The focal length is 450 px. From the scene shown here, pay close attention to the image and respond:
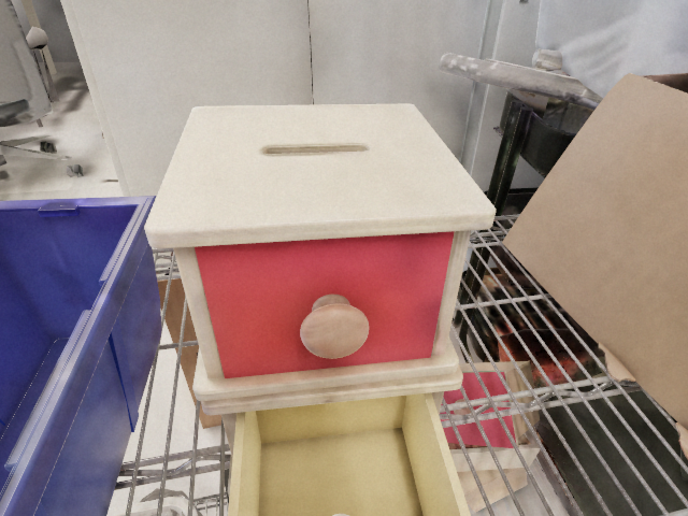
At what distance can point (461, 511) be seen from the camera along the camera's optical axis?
21.4 centimetres

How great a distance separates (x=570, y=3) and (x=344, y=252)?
83.6 cm

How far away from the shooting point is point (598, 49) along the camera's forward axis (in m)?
0.730

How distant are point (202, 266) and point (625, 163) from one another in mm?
425

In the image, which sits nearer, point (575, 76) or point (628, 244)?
point (628, 244)

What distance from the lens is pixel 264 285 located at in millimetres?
210

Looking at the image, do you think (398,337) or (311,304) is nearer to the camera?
(311,304)

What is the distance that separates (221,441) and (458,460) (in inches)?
15.70

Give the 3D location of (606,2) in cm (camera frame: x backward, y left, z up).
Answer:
(-69.4, -41.9, 40.7)

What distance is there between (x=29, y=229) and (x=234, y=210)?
0.265 metres

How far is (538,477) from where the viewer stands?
0.736 metres

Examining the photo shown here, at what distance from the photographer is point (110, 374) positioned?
0.293 m

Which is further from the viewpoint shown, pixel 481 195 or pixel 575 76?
pixel 575 76

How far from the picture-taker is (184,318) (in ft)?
1.478

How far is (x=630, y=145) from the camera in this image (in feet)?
1.418

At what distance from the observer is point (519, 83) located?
0.859 m

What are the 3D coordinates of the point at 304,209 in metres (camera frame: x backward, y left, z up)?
(-0.193, 0.017, 0.021)
